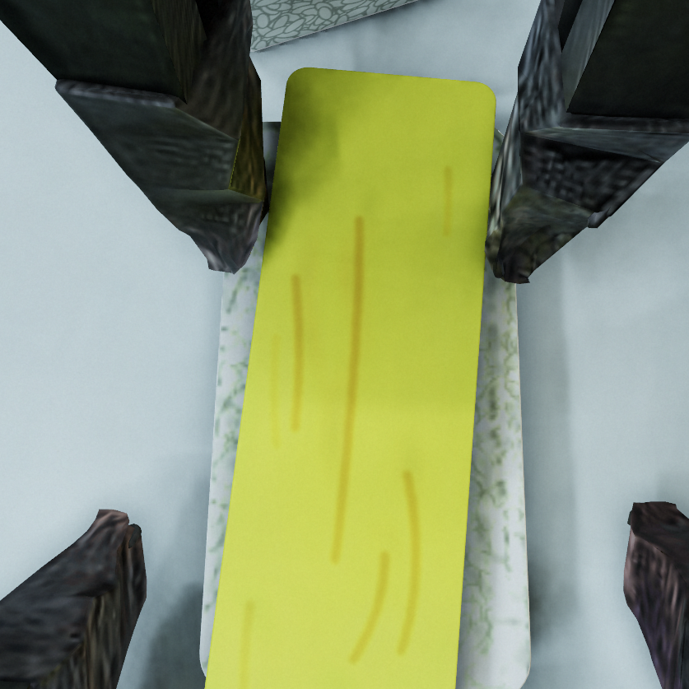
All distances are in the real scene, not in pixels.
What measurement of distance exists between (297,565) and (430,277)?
0.034 metres

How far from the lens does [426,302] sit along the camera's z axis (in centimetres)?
11.0

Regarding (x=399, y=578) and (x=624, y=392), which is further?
(x=624, y=392)

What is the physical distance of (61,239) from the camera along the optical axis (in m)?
0.154

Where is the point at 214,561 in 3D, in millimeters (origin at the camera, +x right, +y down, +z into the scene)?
(-15, 25, 116)

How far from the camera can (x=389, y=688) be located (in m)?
0.100

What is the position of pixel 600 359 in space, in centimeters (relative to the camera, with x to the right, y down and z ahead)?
(3.8, 0.2, 14.5)

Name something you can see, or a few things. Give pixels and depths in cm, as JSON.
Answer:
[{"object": "yellow block", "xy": [373, 187], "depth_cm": 11.4}]

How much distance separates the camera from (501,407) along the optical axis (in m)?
0.119

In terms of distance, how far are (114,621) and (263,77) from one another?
0.088 m

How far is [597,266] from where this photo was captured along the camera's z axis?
0.488 feet

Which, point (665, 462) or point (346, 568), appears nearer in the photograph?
point (346, 568)

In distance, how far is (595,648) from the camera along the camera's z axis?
135mm

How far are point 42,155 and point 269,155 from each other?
0.048 metres

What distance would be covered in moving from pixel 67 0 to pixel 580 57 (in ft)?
0.137

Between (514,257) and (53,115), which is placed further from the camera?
(53,115)

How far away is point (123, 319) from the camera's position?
0.493 ft

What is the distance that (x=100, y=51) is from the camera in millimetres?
82
